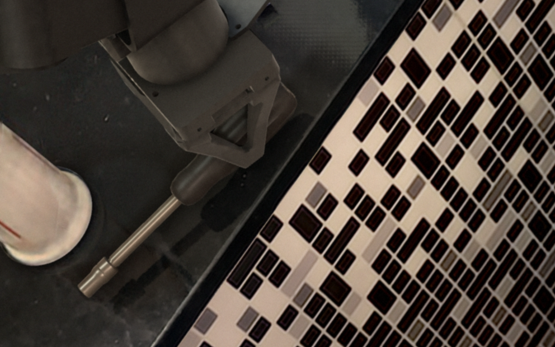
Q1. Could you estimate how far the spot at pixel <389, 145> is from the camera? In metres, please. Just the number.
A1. 1.22

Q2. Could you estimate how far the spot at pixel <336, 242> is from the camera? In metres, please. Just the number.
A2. 1.22

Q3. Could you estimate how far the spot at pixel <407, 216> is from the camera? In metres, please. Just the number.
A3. 1.27

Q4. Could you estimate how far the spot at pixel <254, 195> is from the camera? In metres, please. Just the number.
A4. 1.06

